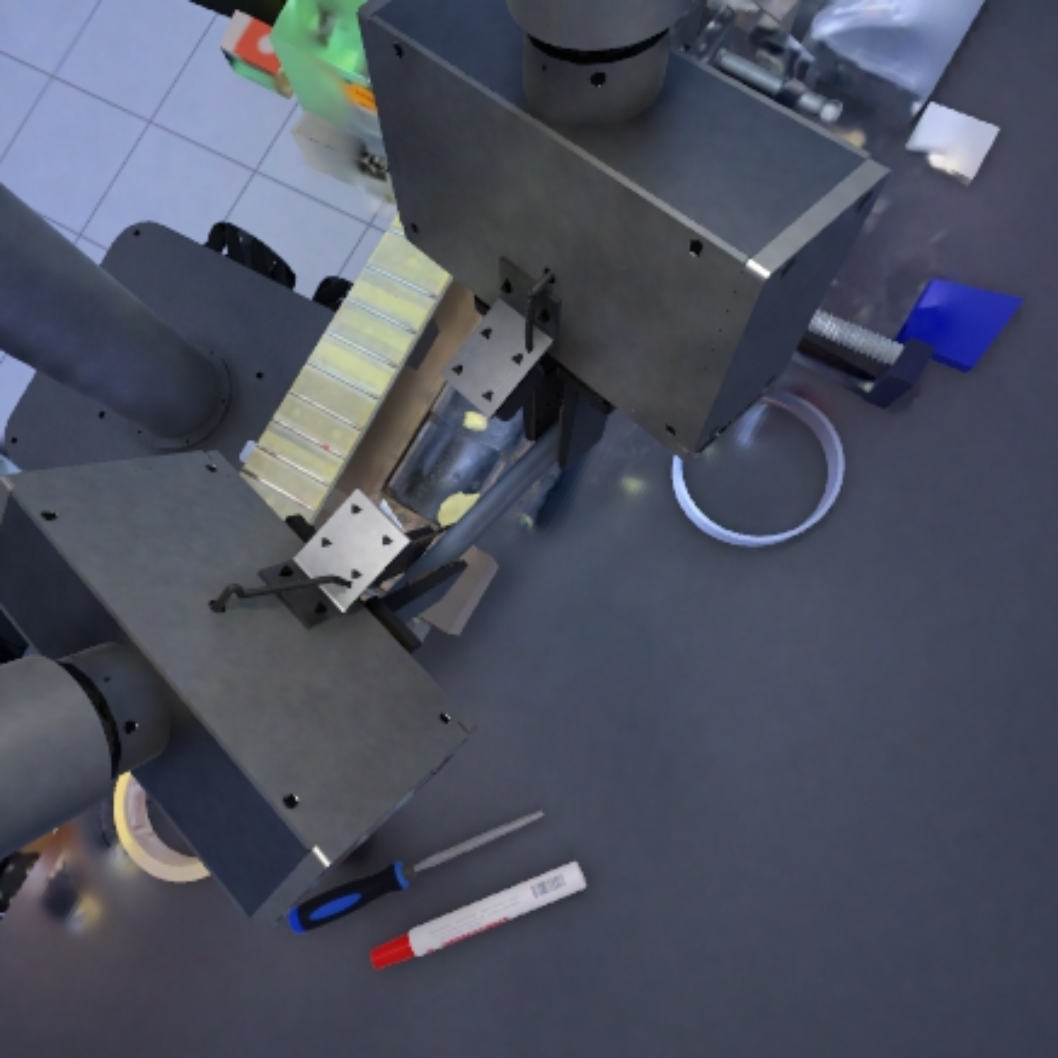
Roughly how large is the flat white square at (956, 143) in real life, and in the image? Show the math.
True span ≈ 4.7 cm
Edge pixels: (917, 124), (983, 157)
Span in the image = √((983 − 917)² + (157 − 124)²) = 74 px
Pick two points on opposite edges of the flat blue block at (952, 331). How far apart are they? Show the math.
True span ≈ 5.0 cm
Edge pixels: (937, 362), (974, 288)
Span in the image = √((974 − 937)² + (362 − 288)²) = 83 px
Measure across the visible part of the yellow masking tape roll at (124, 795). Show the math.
True span ≈ 7.8 cm
Edge pixels: (114, 793), (182, 880)
Span in the image = √((182 − 114)² + (880 − 793)²) = 110 px
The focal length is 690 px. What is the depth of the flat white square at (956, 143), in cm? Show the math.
Depth = focal length × true span / span in the image = 690 × 4.7 / 74 = 43.8 cm
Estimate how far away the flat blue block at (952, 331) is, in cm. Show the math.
Depth = focal length × true span / span in the image = 690 × 5.0 / 83 = 41.6 cm
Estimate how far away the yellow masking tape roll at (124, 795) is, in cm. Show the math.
Depth = focal length × true span / span in the image = 690 × 7.8 / 110 = 48.9 cm
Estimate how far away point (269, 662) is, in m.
0.21
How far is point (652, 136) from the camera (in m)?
0.17
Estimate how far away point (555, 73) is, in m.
0.17
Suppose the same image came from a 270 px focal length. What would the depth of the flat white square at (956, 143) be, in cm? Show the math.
Depth = focal length × true span / span in the image = 270 × 4.7 / 74 = 17.1 cm
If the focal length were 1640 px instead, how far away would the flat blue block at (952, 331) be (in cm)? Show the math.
Depth = focal length × true span / span in the image = 1640 × 5.0 / 83 = 98.8 cm
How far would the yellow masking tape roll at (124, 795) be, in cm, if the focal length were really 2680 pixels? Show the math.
Depth = focal length × true span / span in the image = 2680 × 7.8 / 110 = 190.0 cm
